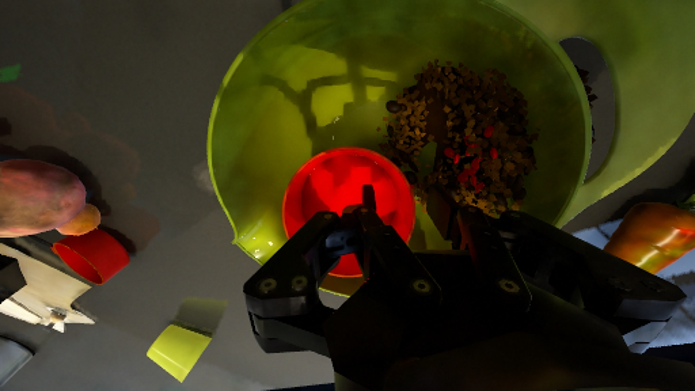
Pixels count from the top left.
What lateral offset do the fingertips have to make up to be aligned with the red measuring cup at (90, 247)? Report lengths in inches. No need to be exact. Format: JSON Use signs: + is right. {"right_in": -14}
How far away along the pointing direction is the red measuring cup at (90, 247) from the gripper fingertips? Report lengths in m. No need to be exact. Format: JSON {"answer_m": 0.08}
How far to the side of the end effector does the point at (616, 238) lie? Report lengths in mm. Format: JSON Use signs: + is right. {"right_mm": 193}
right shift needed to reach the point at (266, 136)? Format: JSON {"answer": false}
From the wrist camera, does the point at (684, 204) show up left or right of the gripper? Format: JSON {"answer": "right"}
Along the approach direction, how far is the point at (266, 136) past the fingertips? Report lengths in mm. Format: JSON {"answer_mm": 17}
